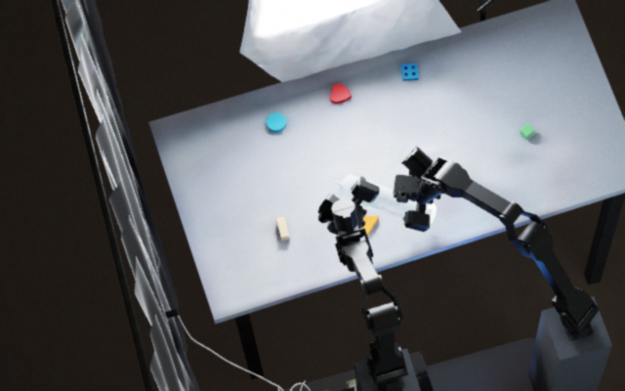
If I'm looking through this camera, how far away is the red heart block at (x=344, y=95), in feet? No need to be exact.
15
Depth to pixel (x=580, y=125), please. Report lengths in feet. No need to be exact.
14
From this vantage point, how far off is pixel (x=170, y=175), in feet? No need to be exact.
14
Pixel (x=100, y=192) or pixel (x=270, y=108): which one is farther away from the camera?
pixel (x=270, y=108)
